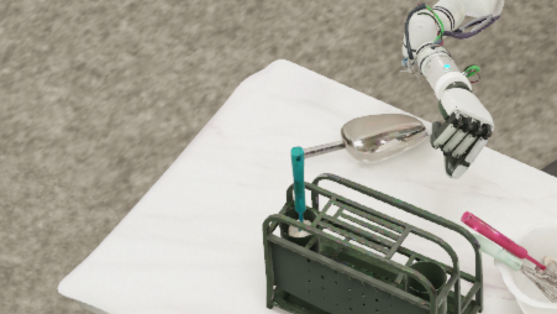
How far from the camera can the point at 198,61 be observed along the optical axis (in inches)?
238.57

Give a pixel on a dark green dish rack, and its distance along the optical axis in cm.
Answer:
(368,304), 444.6 cm

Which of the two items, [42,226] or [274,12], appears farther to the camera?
[274,12]

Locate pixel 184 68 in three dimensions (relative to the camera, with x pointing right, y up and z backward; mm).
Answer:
(-225, 211, -6045)

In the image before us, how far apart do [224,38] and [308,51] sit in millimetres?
210

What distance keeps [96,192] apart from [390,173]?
1.16 meters

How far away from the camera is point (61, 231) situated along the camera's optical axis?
18.718ft

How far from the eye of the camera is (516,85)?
5.95m

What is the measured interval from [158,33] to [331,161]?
1379 millimetres

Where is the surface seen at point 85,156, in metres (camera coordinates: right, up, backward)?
(-0.448, 0.001, -5.863)

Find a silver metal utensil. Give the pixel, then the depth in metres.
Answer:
(356, 136), 4.867 metres

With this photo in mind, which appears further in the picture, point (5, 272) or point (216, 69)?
point (216, 69)

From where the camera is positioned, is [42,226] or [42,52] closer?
[42,226]

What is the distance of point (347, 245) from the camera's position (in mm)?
4348

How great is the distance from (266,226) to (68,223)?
1363mm

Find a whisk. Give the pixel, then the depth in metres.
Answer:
[504, 255], 4.476 metres

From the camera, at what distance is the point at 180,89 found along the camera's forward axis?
236.09 inches

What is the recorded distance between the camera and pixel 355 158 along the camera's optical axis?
4.81 metres

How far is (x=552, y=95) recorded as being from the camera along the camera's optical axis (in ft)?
19.42

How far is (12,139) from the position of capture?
232.80 inches
